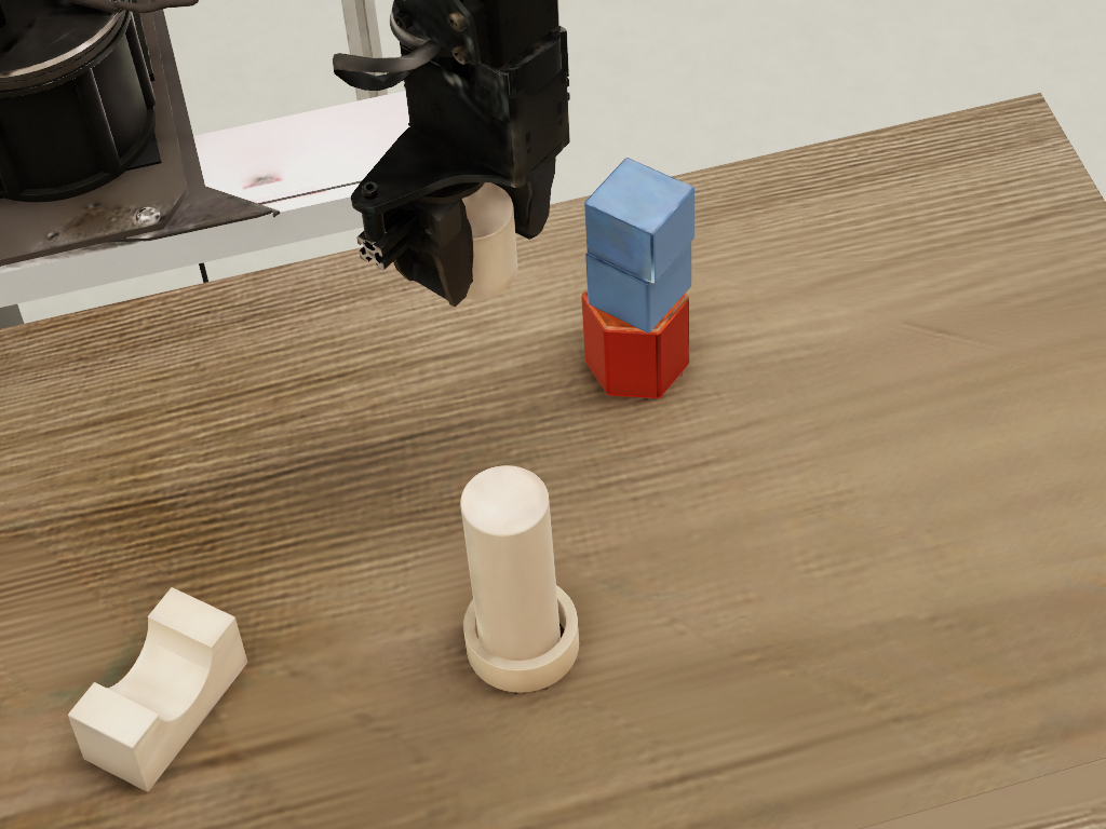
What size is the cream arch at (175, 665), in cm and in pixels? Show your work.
Physical size ≈ 6.8 cm
Opposite edges: (98, 766), (218, 610)
Apparent size = √((218 − 98)² + (766 − 610)²) = 197 px
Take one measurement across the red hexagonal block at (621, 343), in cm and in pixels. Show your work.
Physical size ≈ 4.1 cm
Opposite edges: (584, 343), (688, 343)
Apparent size = 688 − 584 = 104 px
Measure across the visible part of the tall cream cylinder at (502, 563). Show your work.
Physical size ≈ 2.9 cm
Opposite edges: (468, 568), (553, 558)
Apparent size = √((553 − 468)² + (568 − 558)²) = 86 px
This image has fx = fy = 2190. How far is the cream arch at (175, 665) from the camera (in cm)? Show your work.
Distance from the camera = focal length × physical size / apparent size = 2190 × 6.8 / 197 = 75.6 cm
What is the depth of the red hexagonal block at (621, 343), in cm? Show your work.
Distance from the camera = focal length × physical size / apparent size = 2190 × 4.1 / 104 = 86.3 cm
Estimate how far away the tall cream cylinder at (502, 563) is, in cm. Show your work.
Distance from the camera = focal length × physical size / apparent size = 2190 × 2.9 / 86 = 73.8 cm
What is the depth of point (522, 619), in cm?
75.7
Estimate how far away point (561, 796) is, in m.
0.757
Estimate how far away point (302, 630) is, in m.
0.807
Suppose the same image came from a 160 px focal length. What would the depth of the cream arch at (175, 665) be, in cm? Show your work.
Distance from the camera = focal length × physical size / apparent size = 160 × 6.8 / 197 = 5.5 cm
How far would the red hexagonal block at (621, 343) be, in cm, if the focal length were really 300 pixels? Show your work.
Distance from the camera = focal length × physical size / apparent size = 300 × 4.1 / 104 = 11.8 cm
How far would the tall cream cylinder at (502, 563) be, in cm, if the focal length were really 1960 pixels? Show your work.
Distance from the camera = focal length × physical size / apparent size = 1960 × 2.9 / 86 = 66.1 cm
